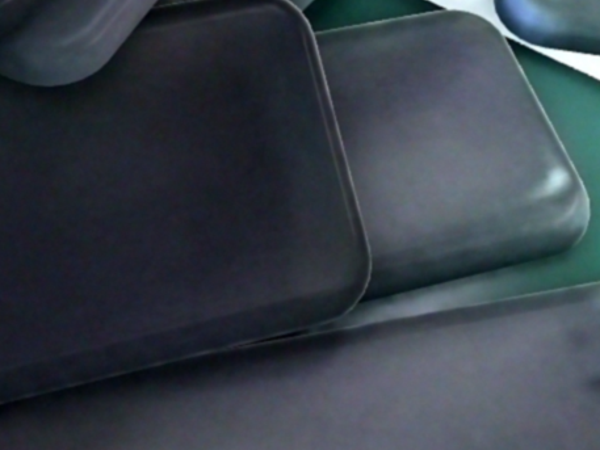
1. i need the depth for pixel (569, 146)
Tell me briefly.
The depth of pixel (569, 146) is 11 inches.
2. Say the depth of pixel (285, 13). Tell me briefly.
The scene depth at pixel (285, 13) is 10 inches.
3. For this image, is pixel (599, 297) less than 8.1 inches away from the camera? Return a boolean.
false
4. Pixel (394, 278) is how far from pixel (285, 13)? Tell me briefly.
The Euclidean distance from pixel (285, 13) to pixel (394, 278) measures 2 inches.
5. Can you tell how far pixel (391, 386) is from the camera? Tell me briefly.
The z-distance from the camera to pixel (391, 386) is 10 inches.
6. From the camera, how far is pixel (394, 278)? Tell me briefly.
Measured from the camera, pixel (394, 278) is 10 inches away.
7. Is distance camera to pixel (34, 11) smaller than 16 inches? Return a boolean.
true
